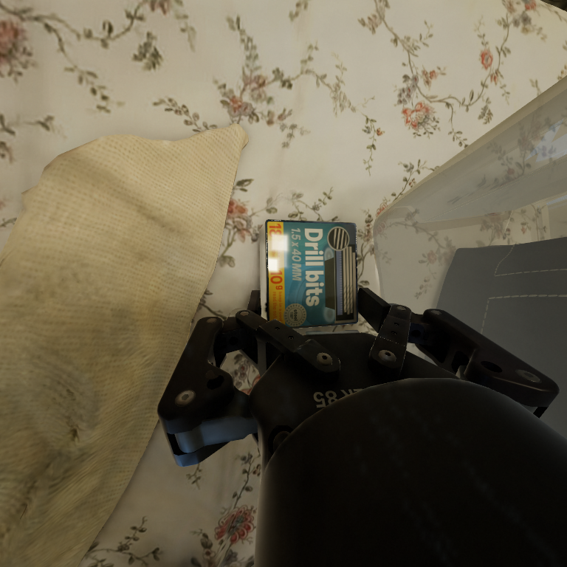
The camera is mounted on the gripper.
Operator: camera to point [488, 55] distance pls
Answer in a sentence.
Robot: It's roughly 21.0 centimetres from the lens.
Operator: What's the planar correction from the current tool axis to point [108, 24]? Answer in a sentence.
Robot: The sideways and vertical offset from the gripper's axis to point [108, 24] is 15.2 centimetres to the left and 20.5 centimetres up.
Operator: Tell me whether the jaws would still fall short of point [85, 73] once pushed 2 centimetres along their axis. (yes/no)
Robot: Yes
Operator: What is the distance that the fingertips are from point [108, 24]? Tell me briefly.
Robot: 26.0 centimetres.
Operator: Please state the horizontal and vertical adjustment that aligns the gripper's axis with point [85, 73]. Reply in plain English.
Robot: Needs 16.4 centimetres to the left and 16.6 centimetres up to point at point [85, 73].
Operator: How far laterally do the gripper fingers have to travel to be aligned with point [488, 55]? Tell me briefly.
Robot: Estimate: 22.0 centimetres to the right.
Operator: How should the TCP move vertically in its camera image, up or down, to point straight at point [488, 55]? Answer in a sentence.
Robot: Go up.
